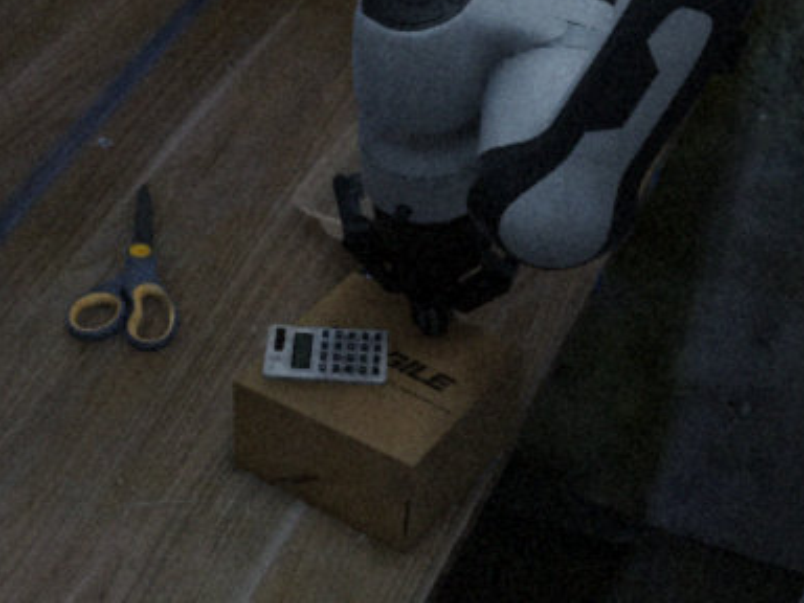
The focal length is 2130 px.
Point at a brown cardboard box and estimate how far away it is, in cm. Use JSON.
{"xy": [313, 447], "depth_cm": 147.8}
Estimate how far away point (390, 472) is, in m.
1.445
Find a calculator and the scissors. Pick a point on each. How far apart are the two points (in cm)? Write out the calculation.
Calculator: at (319, 352), depth ≈ 150.6 cm
Scissors: at (137, 281), depth ≈ 168.5 cm
Gap across the image ≈ 15.7 cm
Depth gap = 168.5 − 150.6 = 17.9 cm
Straight-line distance = √(gap across the image² + depth gap²) = √(15.7² + 17.9²) = 23.8 cm
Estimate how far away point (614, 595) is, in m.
2.638
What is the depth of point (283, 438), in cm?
149.1
